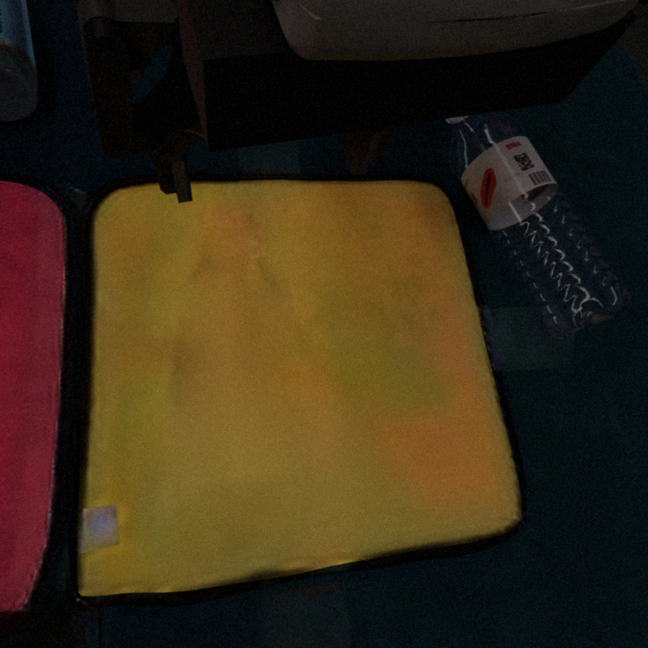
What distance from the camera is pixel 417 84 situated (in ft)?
0.348

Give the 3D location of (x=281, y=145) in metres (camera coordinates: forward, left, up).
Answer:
(0.424, 0.035, 0.148)

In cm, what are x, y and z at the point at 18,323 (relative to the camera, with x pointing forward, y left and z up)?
(33.0, 19.8, 0.0)

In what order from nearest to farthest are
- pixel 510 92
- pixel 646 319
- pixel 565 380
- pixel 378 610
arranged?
1. pixel 510 92
2. pixel 378 610
3. pixel 565 380
4. pixel 646 319

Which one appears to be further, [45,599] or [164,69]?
[164,69]

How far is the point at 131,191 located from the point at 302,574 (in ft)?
0.955

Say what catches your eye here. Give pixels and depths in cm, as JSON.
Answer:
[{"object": "yellow mat", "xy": [281, 326], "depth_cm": 36.1}, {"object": "clear water bottle", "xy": [562, 307], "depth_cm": 35.8}]

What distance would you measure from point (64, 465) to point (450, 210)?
339mm

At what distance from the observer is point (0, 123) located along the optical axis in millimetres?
385

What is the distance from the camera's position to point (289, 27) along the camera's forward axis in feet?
0.262

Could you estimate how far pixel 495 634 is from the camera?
315 millimetres

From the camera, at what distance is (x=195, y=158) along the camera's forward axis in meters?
0.404

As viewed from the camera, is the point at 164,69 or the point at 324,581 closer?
the point at 324,581

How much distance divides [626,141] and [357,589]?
1.570 ft

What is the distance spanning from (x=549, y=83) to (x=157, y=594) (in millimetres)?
306

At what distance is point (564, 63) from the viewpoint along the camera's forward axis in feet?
0.373

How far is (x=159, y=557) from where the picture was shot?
295 mm

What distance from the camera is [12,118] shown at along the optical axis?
38.2 centimetres
